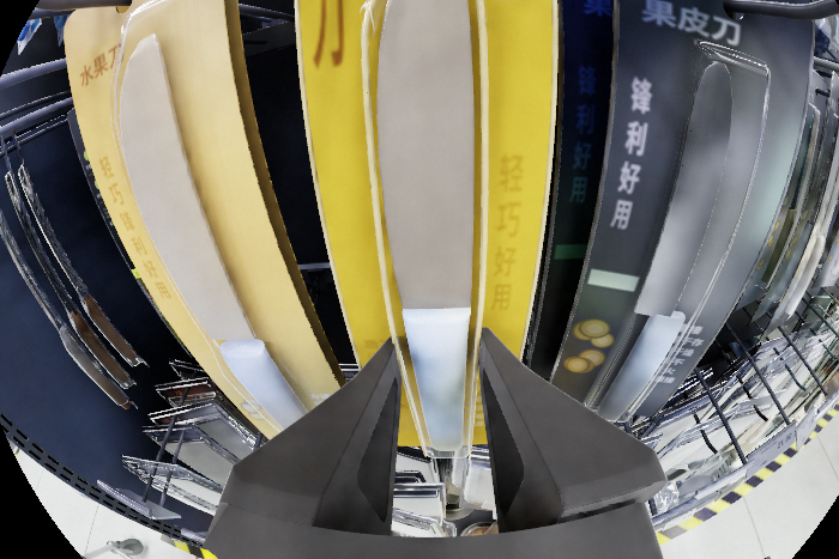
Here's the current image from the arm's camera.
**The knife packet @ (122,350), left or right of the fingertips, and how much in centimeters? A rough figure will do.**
left by 34

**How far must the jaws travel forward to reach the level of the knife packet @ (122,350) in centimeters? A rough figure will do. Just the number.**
6

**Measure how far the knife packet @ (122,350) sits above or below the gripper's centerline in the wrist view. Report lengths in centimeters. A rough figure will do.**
down by 11

